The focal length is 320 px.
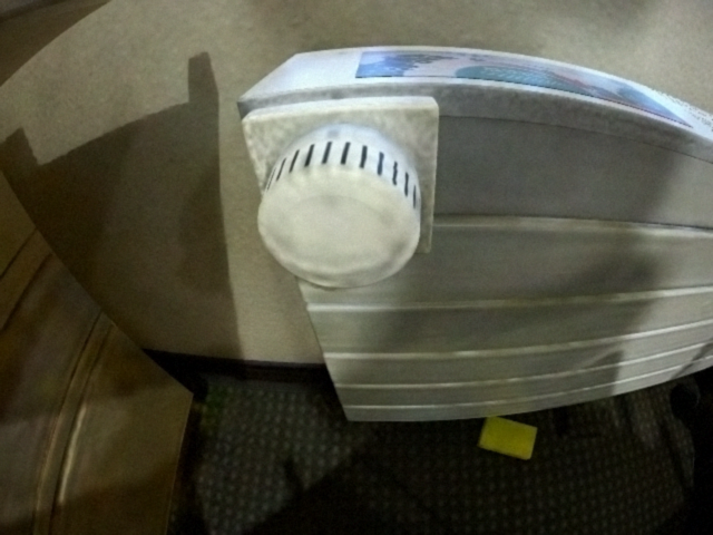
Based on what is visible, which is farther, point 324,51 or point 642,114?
point 324,51

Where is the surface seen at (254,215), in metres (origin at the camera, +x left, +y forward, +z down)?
(0.104, 0.314, -0.053)

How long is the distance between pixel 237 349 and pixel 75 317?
0.293 meters

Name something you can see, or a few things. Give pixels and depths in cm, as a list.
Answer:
- white slotted knob [362, 198]: 10.0 cm
- yellow sponge [504, 441]: 50.6 cm
- brown wooden furniture [118, 401]: 34.4 cm

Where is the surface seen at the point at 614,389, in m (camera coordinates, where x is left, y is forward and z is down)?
(-0.413, 0.369, 0.196)

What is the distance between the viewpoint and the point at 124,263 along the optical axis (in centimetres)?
38.5

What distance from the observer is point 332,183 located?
9.7 cm

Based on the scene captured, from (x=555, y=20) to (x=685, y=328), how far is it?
0.376 meters

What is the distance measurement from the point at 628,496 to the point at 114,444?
0.948 metres

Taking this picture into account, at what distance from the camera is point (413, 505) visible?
46.5 cm

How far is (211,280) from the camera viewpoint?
395 millimetres

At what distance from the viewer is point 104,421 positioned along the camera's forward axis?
30.6cm

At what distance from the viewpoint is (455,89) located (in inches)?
4.31

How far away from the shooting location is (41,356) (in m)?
0.226

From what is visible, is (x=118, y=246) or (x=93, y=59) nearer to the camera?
(x=93, y=59)

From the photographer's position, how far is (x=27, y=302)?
0.712ft

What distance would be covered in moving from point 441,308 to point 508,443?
0.481m

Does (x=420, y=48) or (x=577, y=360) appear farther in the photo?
(x=577, y=360)
